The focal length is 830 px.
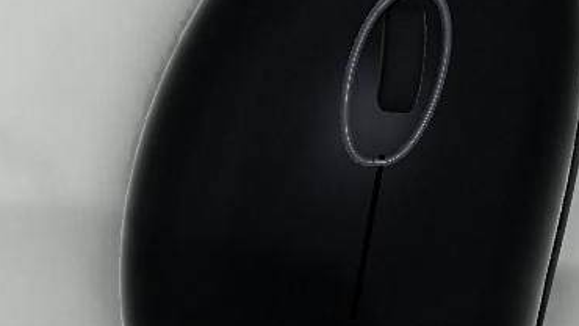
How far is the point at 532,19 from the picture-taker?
0.112 meters

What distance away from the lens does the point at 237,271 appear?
0.373 feet

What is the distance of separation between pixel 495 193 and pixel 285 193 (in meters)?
0.029

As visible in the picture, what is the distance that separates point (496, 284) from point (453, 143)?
0.89 inches

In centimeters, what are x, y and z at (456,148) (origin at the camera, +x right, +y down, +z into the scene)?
(2.2, -0.2, 11.2)

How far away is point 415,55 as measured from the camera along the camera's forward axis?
106 mm

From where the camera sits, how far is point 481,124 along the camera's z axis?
11.2 centimetres

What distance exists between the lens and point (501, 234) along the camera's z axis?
0.117 m

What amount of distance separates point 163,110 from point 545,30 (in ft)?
0.173

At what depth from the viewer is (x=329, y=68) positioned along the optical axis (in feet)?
0.358

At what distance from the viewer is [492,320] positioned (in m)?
0.120

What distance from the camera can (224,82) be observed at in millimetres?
111

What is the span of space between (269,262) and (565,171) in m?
0.045

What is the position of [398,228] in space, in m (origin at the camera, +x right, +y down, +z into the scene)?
(0.015, 0.009, 0.113)

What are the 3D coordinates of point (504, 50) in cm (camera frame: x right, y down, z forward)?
(2.8, -1.5, 11.1)

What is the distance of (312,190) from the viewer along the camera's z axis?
11.1cm

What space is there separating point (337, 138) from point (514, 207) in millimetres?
27
